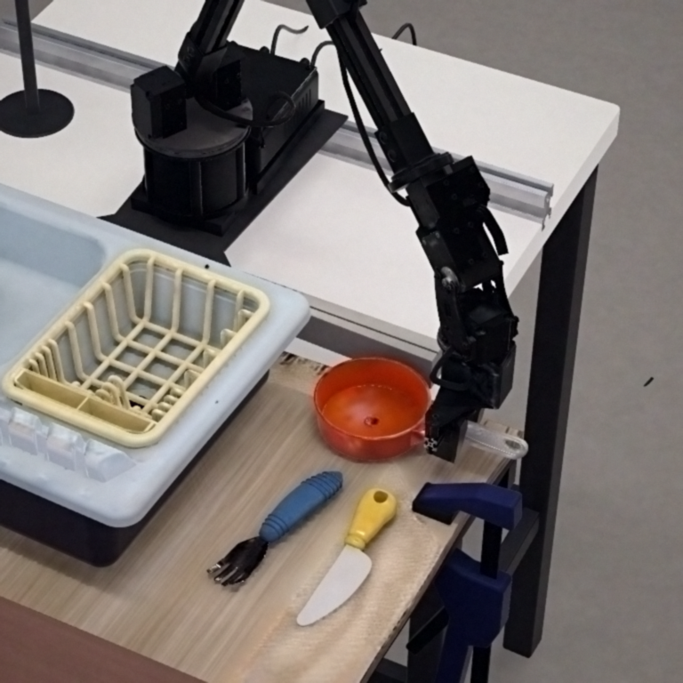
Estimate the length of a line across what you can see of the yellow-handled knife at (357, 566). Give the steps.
Actual size: about 2.5 cm
Endpoints: (338, 556), (368, 572)
Size in pixels = sqrt((368 - 338)^2 + (572 - 556)^2) = 34 px
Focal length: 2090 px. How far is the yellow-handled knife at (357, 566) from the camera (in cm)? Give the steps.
Distance = focal length * actual size / size in pixels = 2090 * 2.5 / 34 = 153.7 cm
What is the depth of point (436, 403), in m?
1.517
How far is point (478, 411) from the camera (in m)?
1.568
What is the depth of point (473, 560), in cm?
157.8
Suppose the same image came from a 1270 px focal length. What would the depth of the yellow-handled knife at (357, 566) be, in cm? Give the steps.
Distance = focal length * actual size / size in pixels = 1270 * 2.5 / 34 = 93.4 cm
